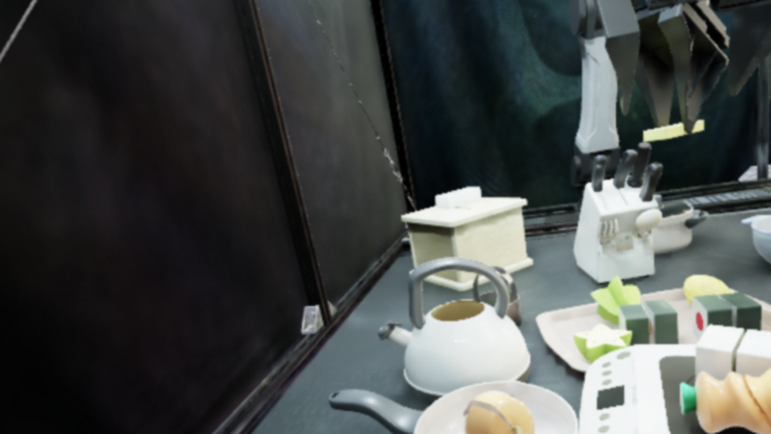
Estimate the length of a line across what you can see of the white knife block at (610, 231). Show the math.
Real span ≈ 9.7 cm
Endpoints: (578, 229), (652, 234)
Apparent span = √((652 - 578)² + (234 - 229)²) = 74 px
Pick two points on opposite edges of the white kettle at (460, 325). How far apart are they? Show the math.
Real span ≈ 11.0 cm
Endpoints: (399, 346), (506, 311)
Apparent span = √((506 - 399)² + (346 - 311)²) = 113 px
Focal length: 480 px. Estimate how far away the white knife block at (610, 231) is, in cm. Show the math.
Depth = focal length × real span / apparent span = 480 × 9.7 / 74 = 62.9 cm
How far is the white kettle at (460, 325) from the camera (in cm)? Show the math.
Depth = focal length × real span / apparent span = 480 × 11.0 / 113 = 46.7 cm
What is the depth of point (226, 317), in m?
0.480
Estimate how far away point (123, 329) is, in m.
0.361
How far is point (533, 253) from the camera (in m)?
0.856
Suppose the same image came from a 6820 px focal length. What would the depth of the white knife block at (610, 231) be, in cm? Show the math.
Depth = focal length × real span / apparent span = 6820 × 9.7 / 74 = 894.0 cm
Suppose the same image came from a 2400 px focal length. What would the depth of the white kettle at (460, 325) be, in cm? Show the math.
Depth = focal length × real span / apparent span = 2400 × 11.0 / 113 = 233.6 cm
